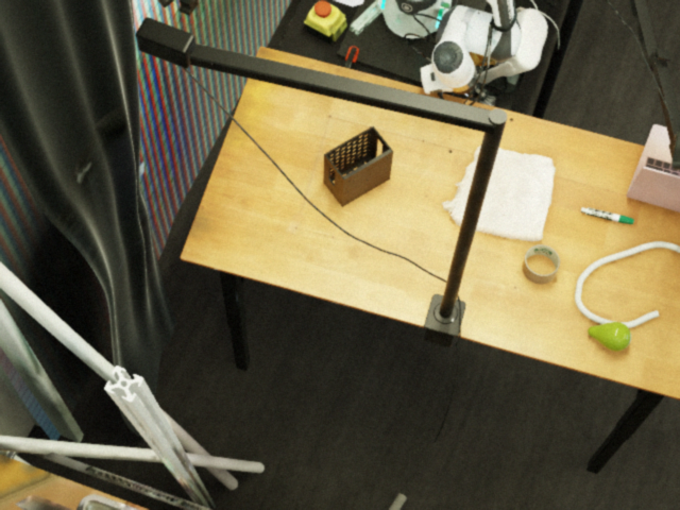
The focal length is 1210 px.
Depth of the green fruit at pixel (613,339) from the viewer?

Depth: 2.62 metres.

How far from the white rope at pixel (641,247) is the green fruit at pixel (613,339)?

About 0.26 metres, straight-line.

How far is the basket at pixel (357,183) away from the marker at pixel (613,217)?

It comes to 0.60 metres.

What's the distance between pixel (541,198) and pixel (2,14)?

Close to 1.40 metres.

